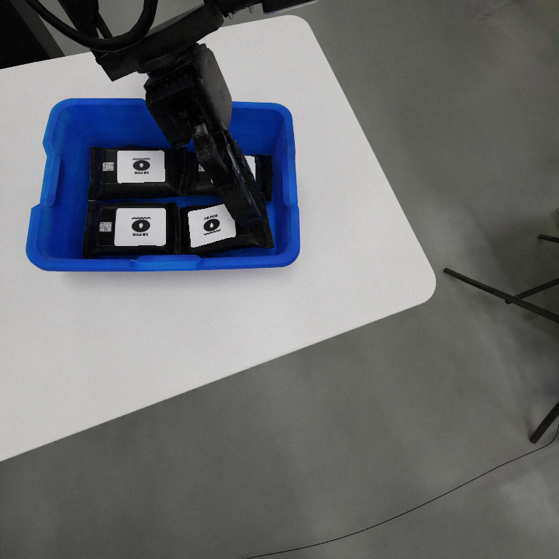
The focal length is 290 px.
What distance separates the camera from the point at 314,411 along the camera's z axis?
3.586 feet

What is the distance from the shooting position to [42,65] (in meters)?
0.501

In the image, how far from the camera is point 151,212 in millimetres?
399

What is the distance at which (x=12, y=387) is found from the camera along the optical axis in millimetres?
369

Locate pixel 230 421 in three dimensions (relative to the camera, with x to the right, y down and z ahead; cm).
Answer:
(-17.9, 51.9, 106.8)

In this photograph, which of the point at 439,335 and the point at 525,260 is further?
the point at 525,260

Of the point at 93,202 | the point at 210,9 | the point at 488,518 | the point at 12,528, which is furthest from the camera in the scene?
the point at 488,518

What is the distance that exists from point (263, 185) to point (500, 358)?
1.267 metres

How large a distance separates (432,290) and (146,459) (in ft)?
3.593

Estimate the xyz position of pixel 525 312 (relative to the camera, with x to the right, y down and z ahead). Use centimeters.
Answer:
(104.1, 14.0, 124.2)

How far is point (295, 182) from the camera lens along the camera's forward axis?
38.9 centimetres

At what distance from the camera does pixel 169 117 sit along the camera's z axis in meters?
0.239

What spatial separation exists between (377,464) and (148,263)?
1111mm

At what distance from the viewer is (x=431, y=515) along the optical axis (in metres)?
1.025

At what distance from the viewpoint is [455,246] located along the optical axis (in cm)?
130.5

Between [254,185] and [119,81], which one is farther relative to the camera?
[119,81]

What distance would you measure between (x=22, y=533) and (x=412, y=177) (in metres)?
2.006
